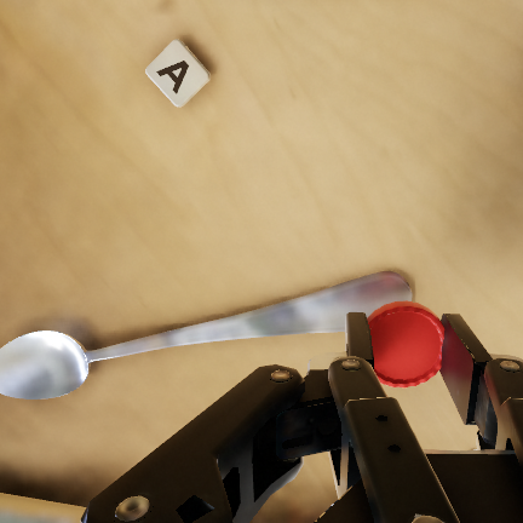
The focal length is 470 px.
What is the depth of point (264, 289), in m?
0.211
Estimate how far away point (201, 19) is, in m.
0.182
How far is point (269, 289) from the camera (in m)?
0.211
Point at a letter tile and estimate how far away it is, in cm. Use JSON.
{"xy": [170, 65], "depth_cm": 18.2}
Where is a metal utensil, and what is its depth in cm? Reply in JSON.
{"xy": [18, 374], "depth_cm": 21.3}
